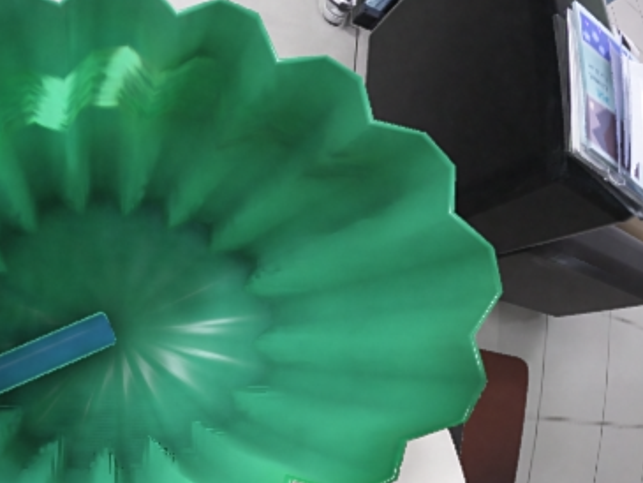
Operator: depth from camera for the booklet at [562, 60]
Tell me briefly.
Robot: About 70.9 cm from the camera.
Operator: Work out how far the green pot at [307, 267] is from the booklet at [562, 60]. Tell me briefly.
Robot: Best guess: 72.4 cm.
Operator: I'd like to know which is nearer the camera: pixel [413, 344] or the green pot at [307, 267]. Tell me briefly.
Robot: It's pixel [413, 344].
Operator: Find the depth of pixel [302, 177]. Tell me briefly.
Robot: The depth is 13.7 cm.
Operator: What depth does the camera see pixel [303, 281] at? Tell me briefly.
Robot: It's about 17.0 cm away.
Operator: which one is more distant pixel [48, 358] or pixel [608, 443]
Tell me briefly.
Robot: Pixel [608, 443] is farther.
